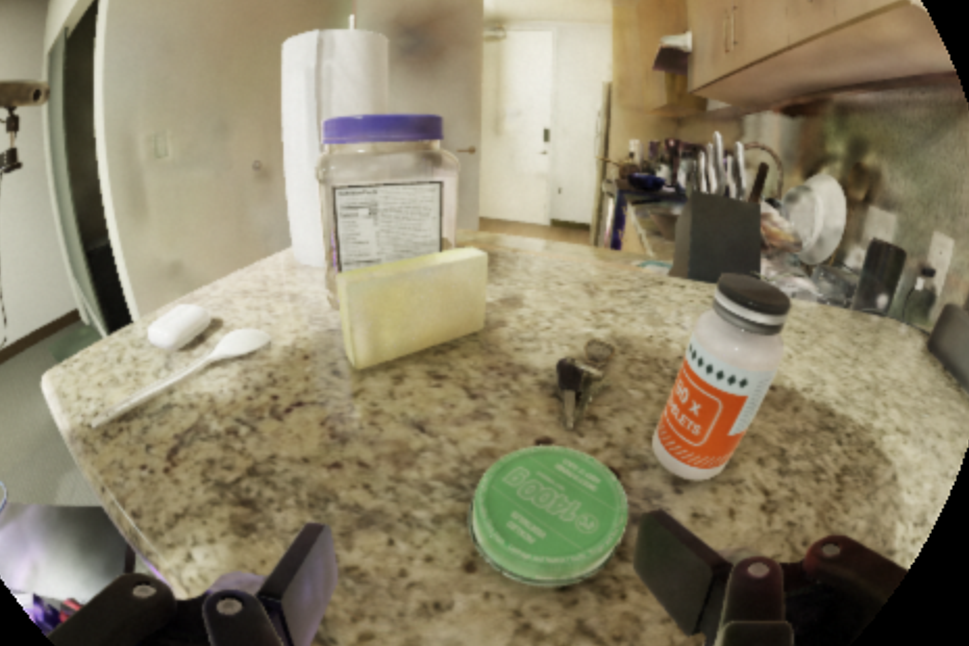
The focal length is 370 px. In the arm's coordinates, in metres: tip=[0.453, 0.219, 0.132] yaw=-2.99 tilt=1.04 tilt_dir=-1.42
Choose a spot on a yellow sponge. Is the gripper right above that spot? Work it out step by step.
Yellow sponge: pixel (436, 299)
Going straight down, the gripper lands at: (477, 588)
Offset right in the picture ≈ -0.024 m
Offset up in the picture ≈ 0.190 m
Picture right, in the arm's axes = (cos(yaw), sin(yaw)) = (cos(-2.99), sin(-2.99)) = (-0.989, -0.151)
Picture up, in the arm's axes = (-sin(yaw), cos(yaw)) = (0.151, -0.989)
Move = offset right × picture right + offset up × picture up = -0.024 × (-0.989, -0.151) + 0.190 × (0.151, -0.989) = (0.052, -0.184) m
New position = tip + move = (0.453, 0.219) + (0.052, -0.184) = (0.505, 0.035) m
Length of the move = √(0.052² + (-0.184)²) = 0.191 m
Lined up (within 0.02 m)? 0.191 ≥ 0.02, so no
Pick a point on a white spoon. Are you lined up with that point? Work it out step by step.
White spoon: pixel (257, 338)
Going straight down, the gripper lands at: (477, 588)
Offset right in the picture ≈ -0.168 m
Offset up in the picture ≈ 0.172 m
Picture right, in the arm's axes = (cos(yaw), sin(yaw)) = (cos(-2.99), sin(-2.99)) = (-0.989, -0.151)
Picture up, in the arm's axes = (-sin(yaw), cos(yaw)) = (0.151, -0.989)
Move = offset right × picture right + offset up × picture up = -0.168 × (-0.989, -0.151) + 0.172 × (0.151, -0.989) = (0.192, -0.145) m
New position = tip + move = (0.453, 0.219) + (0.192, -0.145) = (0.645, 0.074) m
Length of the move = √(0.192² + (-0.145)²) = 0.241 m
Lined up (within 0.02 m)? 0.241 ≥ 0.02, so no
